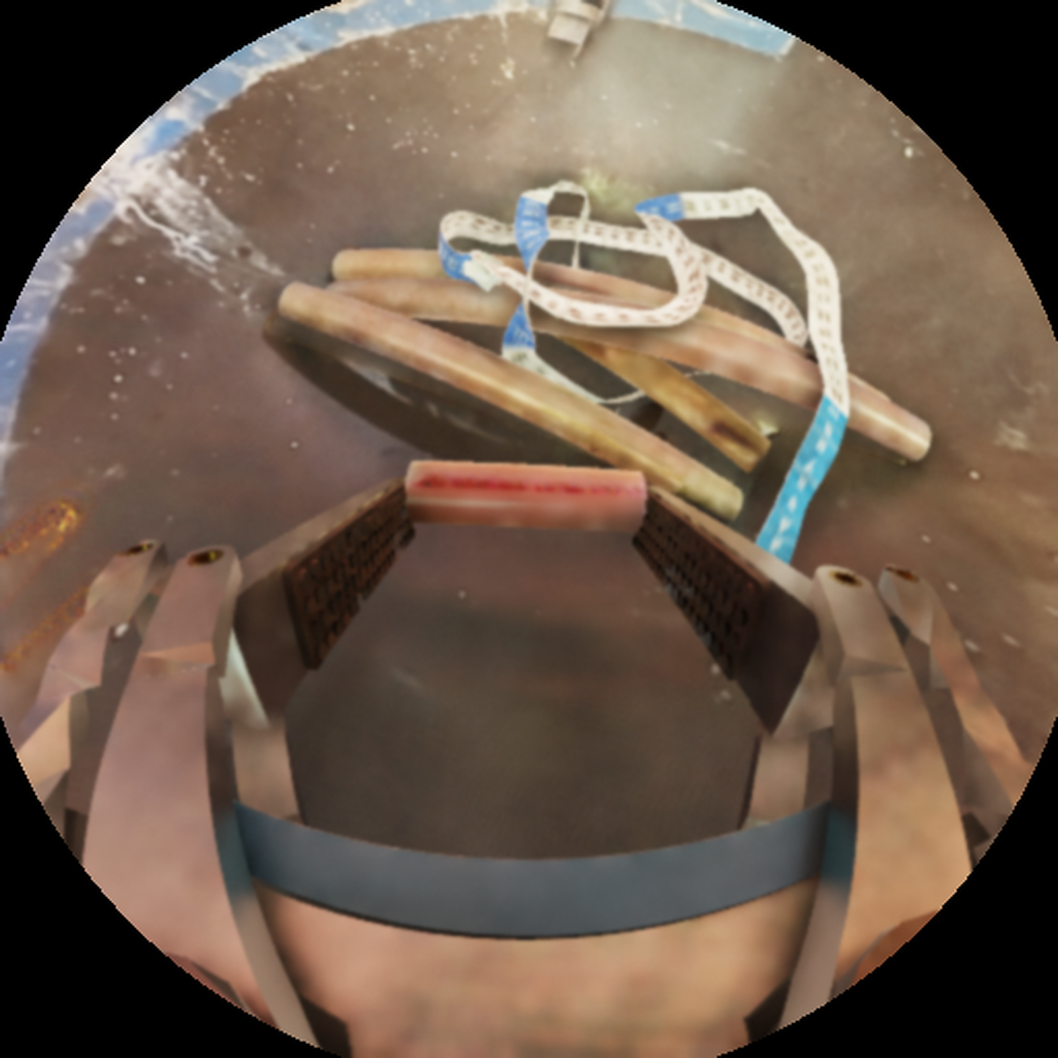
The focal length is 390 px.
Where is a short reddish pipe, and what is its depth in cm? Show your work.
Position in the image: (486, 484)
Edges: (405, 490), (644, 501)
Size in pixels = √((644 − 405)² + (501 − 490)²) = 239 px
Real size ≈ 7.3 cm
Distance = focal length × real size / size in pixels = 390 × 7.3 / 239 = 11.9 cm
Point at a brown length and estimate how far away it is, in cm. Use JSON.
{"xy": [612, 430], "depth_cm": 14.9}
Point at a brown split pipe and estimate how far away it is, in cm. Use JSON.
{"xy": [701, 408], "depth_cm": 16.6}
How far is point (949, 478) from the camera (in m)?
0.100
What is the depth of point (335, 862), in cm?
1.4
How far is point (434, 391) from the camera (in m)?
0.196
